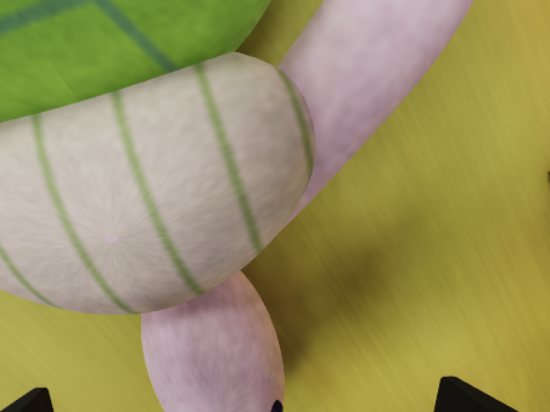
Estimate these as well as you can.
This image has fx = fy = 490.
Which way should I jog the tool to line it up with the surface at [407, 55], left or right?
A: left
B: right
B
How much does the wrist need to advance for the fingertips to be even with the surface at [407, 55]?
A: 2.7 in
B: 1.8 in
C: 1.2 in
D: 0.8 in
A
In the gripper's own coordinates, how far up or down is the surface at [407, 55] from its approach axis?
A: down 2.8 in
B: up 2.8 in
B
